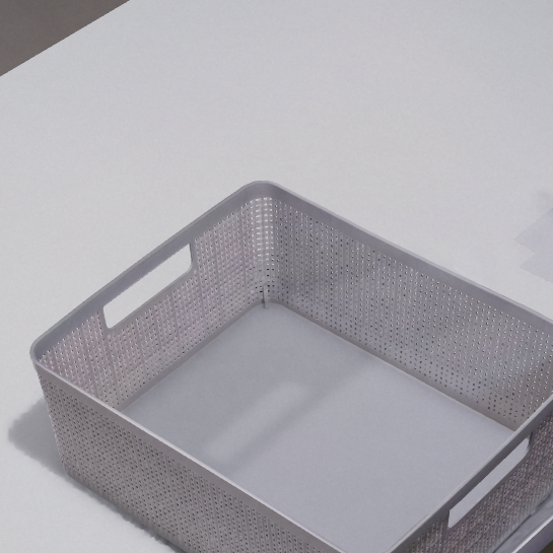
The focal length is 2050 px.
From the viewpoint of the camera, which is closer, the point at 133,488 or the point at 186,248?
the point at 133,488

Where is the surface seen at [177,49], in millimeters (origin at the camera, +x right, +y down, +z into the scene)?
(-100, -229, 2059)

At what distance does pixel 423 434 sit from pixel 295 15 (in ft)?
2.055

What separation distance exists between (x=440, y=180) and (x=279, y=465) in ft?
1.291

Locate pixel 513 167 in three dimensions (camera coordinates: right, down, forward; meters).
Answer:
(0.218, -0.100, 1.888)

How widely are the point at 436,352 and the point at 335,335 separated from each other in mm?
110

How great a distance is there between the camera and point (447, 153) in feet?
6.261

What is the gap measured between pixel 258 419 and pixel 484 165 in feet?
1.283

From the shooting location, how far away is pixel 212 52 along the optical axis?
2.053m

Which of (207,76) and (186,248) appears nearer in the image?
(186,248)

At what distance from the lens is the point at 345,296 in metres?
1.682

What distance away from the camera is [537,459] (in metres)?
1.510

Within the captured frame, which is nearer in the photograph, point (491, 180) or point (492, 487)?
point (492, 487)

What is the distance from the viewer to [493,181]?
1.874 metres

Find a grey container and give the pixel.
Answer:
[359, 483]

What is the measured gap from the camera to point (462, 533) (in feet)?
4.779

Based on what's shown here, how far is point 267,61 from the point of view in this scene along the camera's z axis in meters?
2.037

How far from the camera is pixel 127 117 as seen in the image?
1.972 m
